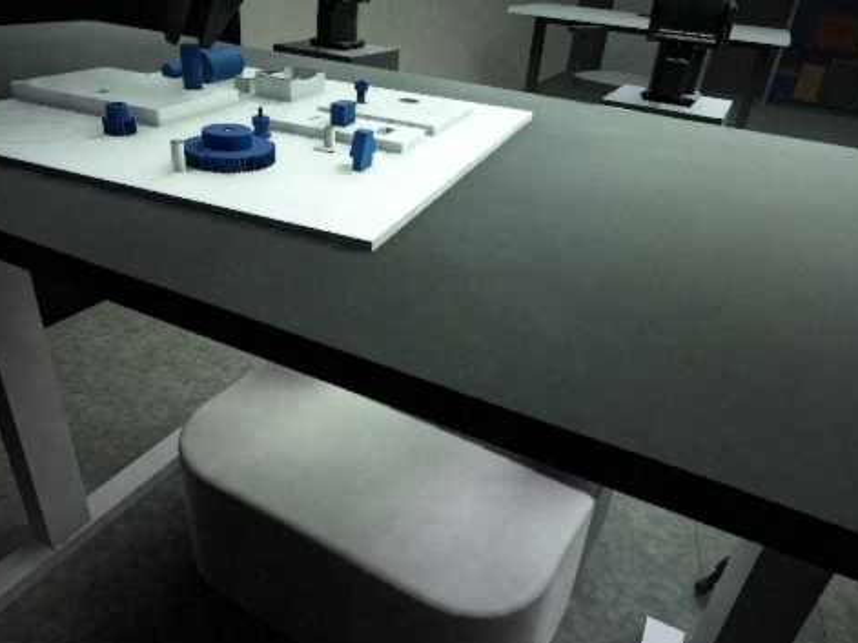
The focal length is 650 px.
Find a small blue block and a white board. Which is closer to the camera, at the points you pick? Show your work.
Small blue block: at (361, 141), depth ≈ 43.1 cm
White board: at (316, 204), depth ≈ 37.9 cm
Compare the depths: 37.9 < 43.1
Closer to the camera: white board
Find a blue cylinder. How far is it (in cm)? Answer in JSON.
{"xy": [188, 64], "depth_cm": 54.6}
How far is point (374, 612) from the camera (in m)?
0.87
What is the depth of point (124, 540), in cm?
120.8
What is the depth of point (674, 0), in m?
0.73
